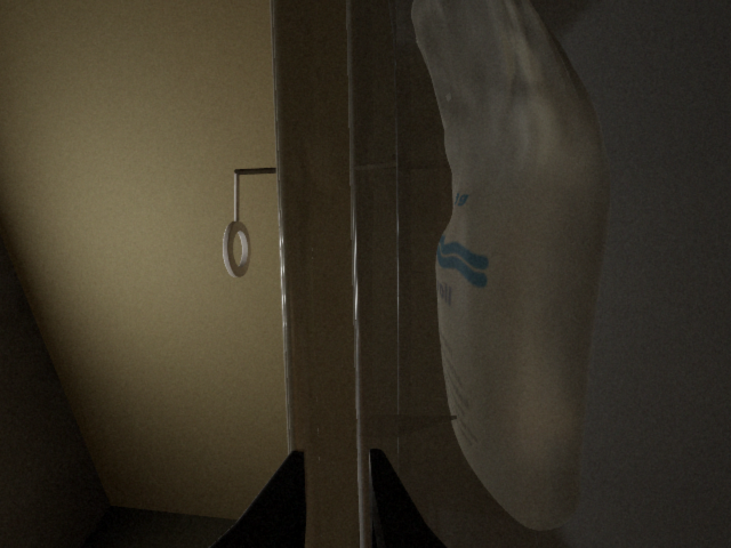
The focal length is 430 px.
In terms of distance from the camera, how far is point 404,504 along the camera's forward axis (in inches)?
3.12

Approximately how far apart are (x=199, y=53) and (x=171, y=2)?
6.42 inches

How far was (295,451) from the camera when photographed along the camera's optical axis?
0.336 ft

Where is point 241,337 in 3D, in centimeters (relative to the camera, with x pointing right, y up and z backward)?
(-54.5, -28.0, -187.6)

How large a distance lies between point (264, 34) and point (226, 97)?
240mm

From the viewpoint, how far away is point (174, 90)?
1476 mm

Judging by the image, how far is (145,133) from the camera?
5.078 feet

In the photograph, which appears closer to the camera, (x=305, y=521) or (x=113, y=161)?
(x=305, y=521)

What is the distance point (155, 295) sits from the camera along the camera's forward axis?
1.836 metres

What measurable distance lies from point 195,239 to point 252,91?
618 mm

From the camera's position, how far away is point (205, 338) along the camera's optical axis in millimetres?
1901

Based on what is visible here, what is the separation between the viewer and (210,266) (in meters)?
1.748

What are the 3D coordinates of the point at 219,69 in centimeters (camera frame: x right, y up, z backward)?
(-49.0, 68.9, -143.3)

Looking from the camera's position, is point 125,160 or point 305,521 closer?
point 305,521

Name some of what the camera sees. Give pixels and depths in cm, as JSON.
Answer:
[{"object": "ring", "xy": [229, 234], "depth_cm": 121.5}]

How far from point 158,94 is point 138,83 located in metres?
0.076

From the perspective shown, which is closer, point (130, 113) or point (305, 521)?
point (305, 521)

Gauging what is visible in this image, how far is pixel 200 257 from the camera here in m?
1.736
